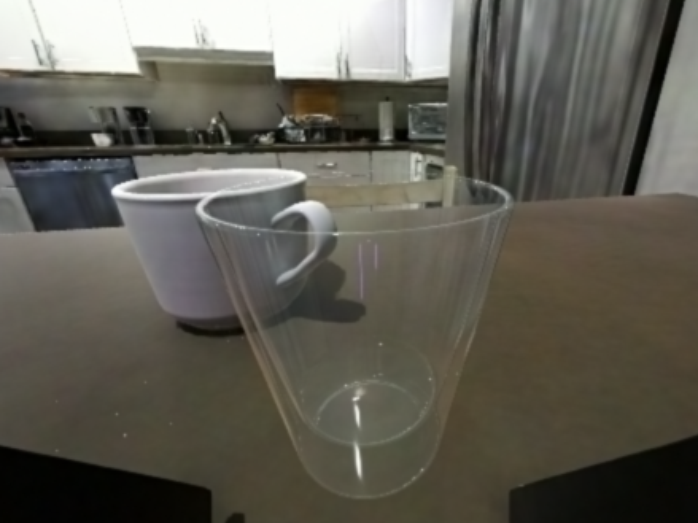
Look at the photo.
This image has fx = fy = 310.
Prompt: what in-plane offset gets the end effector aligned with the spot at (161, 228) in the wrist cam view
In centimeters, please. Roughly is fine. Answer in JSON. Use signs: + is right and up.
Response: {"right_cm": -9, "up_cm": 7}

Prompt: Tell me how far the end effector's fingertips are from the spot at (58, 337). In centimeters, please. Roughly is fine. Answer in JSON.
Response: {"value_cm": 18}

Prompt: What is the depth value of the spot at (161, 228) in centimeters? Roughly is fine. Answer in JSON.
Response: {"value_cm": 13}

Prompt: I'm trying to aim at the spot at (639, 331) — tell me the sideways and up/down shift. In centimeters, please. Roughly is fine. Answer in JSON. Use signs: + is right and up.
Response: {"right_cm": 14, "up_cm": 2}

